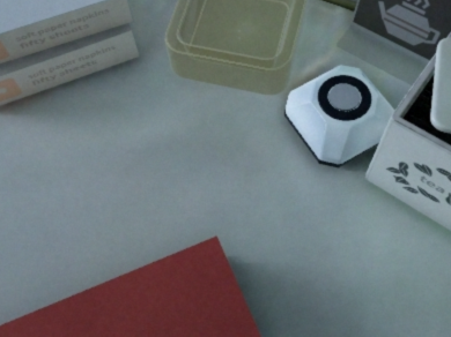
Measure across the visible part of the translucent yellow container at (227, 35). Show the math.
Actual span ≈ 8.9 cm
Opposite edges: (174, 9), (301, 35)
Span in pixels = √((301 - 174)² + (35 - 9)²) = 130 px
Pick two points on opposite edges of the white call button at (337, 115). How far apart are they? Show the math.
Actual span ≈ 5.8 cm
Opposite edges: (303, 141), (376, 87)
Span in pixels = √((376 - 303)² + (141 - 87)²) = 91 px
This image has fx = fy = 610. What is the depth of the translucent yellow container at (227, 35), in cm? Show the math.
Distance = focal length · actual span / span in pixels = 610 · 8.9 / 130 = 41.8 cm
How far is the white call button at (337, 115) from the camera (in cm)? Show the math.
Distance = focal length · actual span / span in pixels = 610 · 5.8 / 91 = 38.9 cm
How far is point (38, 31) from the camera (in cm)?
41.1
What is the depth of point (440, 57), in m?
0.33
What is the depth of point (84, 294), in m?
0.34
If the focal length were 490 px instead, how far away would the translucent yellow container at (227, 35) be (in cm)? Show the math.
Distance = focal length · actual span / span in pixels = 490 · 8.9 / 130 = 33.5 cm
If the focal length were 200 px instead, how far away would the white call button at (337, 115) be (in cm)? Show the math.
Distance = focal length · actual span / span in pixels = 200 · 5.8 / 91 = 12.7 cm
